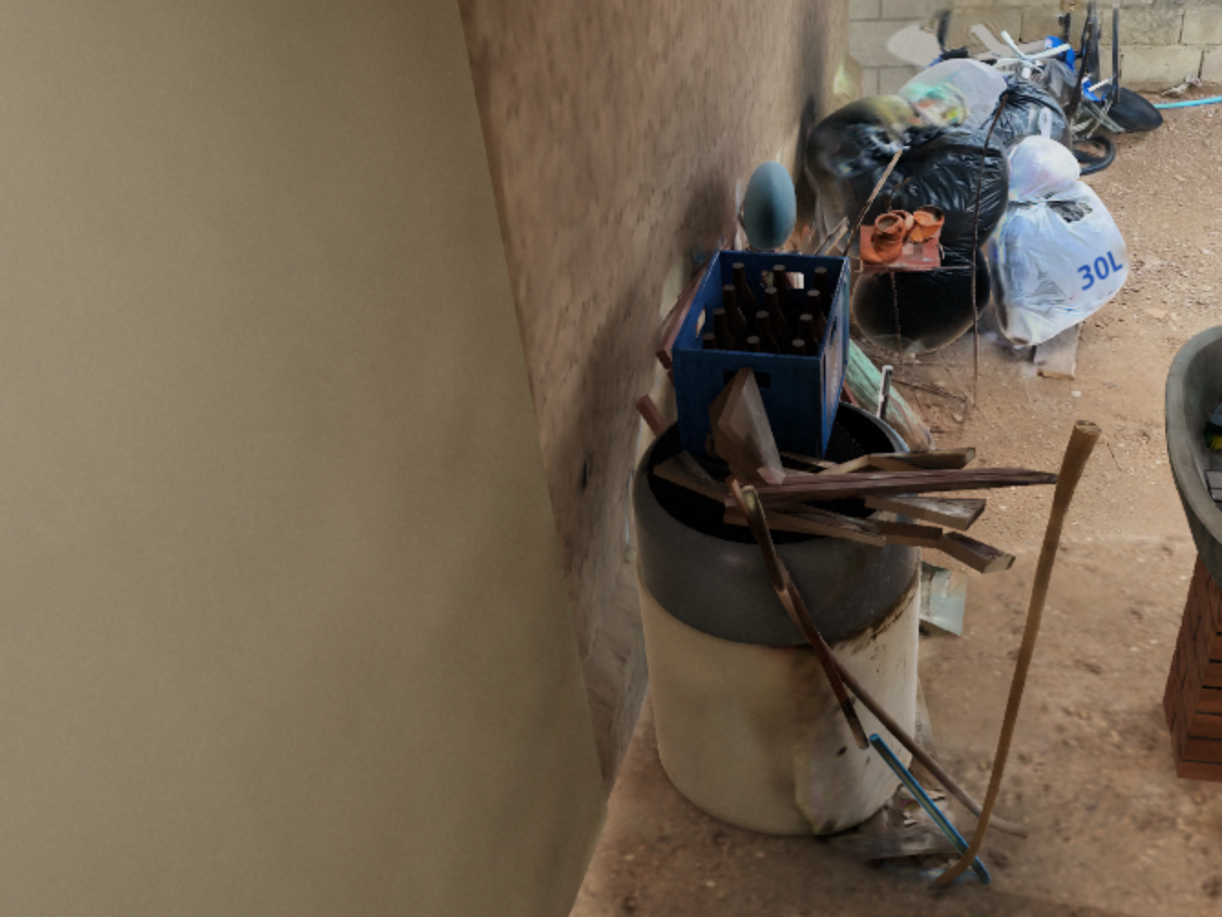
**Could you tell me the width of the white sack at (1073, 251)? Measure in m. Tell me briefly.**
0.45 metres, roughly.

**Depth to the wooden pole at (1067, 483), please. Measure in m. Tell me briefly.**
Roughly 1.85 metres.

